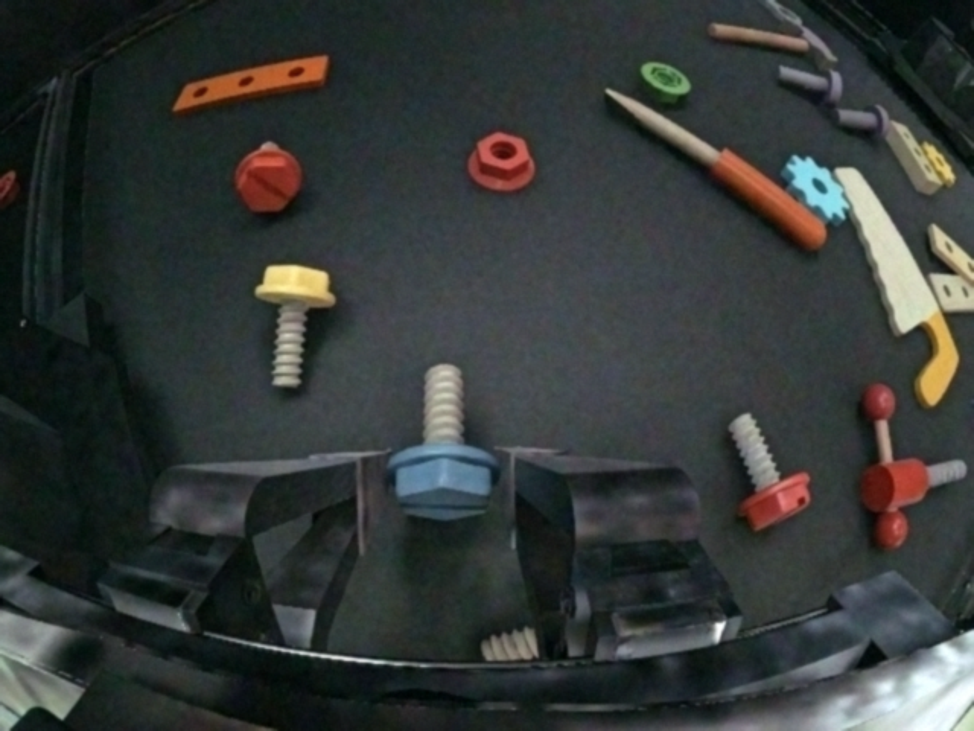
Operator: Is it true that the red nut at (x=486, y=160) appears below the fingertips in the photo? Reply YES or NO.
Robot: NO.
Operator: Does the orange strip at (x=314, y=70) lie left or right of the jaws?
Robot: Left.
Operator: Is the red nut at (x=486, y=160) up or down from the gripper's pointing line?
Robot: Up.
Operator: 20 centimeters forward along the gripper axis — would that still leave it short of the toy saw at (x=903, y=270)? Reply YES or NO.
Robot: NO.
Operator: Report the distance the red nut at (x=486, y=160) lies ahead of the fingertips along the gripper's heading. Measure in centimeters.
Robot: 9.7 centimeters.
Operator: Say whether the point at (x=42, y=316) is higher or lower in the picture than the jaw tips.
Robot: Higher.
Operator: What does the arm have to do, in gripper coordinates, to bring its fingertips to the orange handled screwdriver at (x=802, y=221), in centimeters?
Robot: Right: 18.8 centimeters, up: 8.7 centimeters, forward: 9.1 centimeters.
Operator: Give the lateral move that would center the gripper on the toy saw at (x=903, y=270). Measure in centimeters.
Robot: Right: 29.5 centimeters.
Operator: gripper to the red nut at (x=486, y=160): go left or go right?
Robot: Right.
